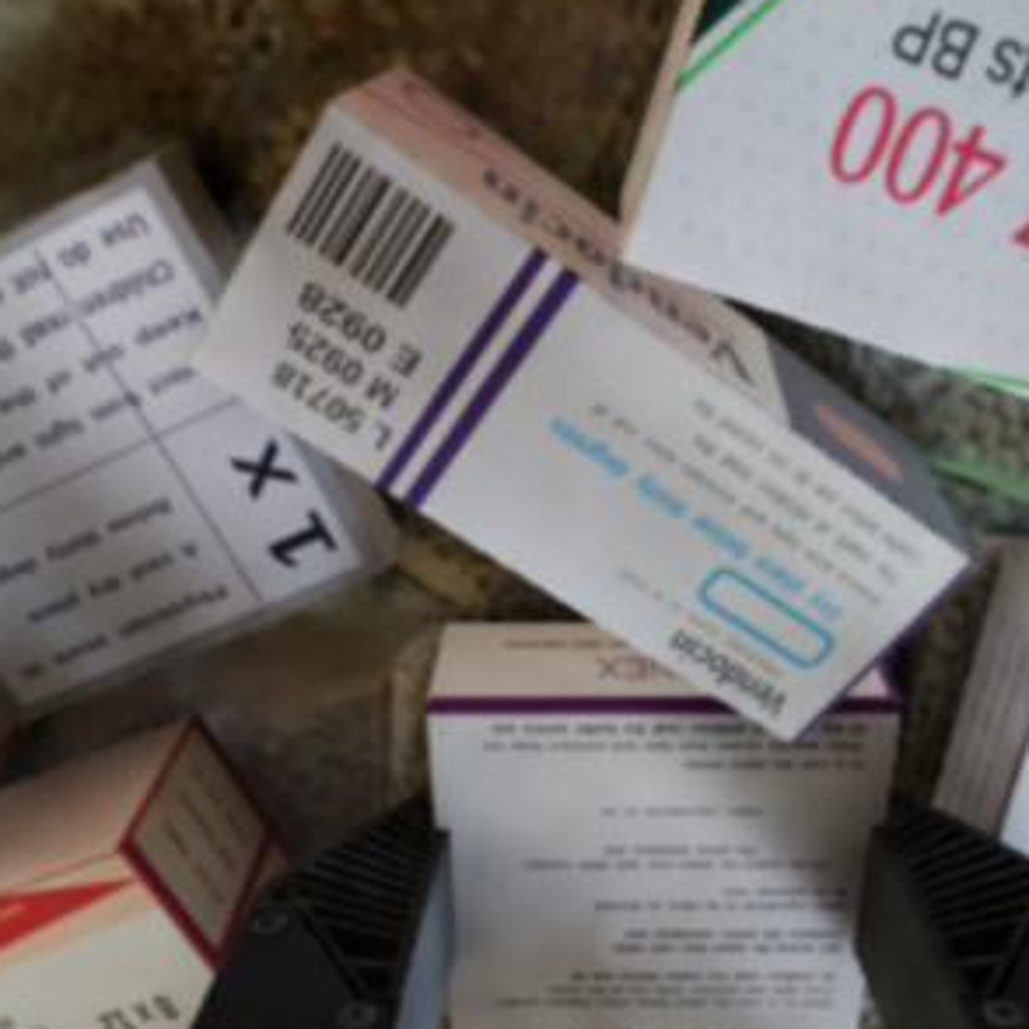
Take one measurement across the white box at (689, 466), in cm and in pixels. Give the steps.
Actual size ≈ 9.5 cm
Edges: (273, 201), (923, 615)
Size in the image = √((923 − 273)² + (615 − 201)²) = 771 px
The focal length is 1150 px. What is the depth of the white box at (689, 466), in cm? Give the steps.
Depth = focal length × actual size / size in the image = 1150 × 9.5 / 771 = 14.2 cm
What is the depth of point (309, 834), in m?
0.221
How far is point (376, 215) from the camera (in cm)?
12.9
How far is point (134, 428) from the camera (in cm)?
17.2
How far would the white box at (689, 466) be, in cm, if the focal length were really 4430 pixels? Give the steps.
Depth = focal length × actual size / size in the image = 4430 × 9.5 / 771 = 54.6 cm
